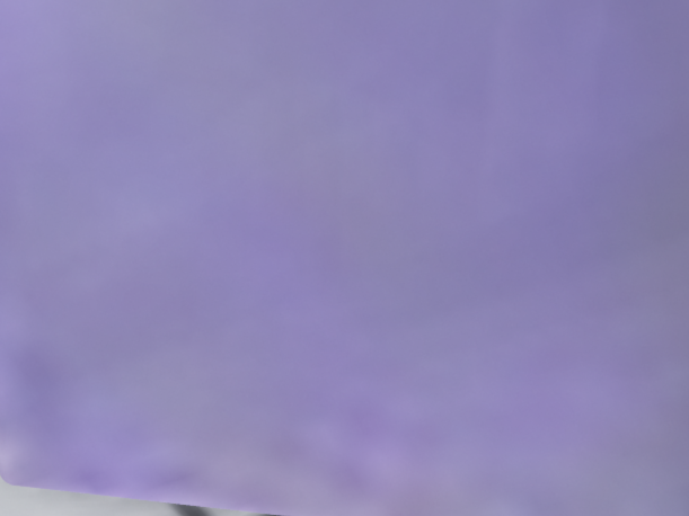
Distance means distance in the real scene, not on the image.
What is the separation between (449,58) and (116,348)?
0.032 meters

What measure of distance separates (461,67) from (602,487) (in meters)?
0.037

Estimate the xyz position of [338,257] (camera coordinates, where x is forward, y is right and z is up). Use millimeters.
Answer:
(80, 0, 0)

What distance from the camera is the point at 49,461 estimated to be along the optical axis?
87 mm

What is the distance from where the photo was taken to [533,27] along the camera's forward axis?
0.073m

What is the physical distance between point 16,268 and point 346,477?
3.0cm

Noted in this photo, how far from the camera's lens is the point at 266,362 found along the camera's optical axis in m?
0.084

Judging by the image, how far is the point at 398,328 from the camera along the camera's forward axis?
0.083 metres

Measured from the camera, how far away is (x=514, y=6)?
0.072m

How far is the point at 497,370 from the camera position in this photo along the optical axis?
85mm

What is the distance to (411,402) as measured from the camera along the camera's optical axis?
0.086 metres

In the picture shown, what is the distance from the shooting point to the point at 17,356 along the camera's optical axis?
82mm

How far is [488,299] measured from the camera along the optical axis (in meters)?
0.082

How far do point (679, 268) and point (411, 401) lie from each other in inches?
0.84

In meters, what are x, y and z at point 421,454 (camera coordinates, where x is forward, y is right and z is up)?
(0.089, 0.006, -0.015)

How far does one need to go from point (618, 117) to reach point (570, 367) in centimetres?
2.0

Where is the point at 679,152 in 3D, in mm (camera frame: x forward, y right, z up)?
(77, 22, 7)
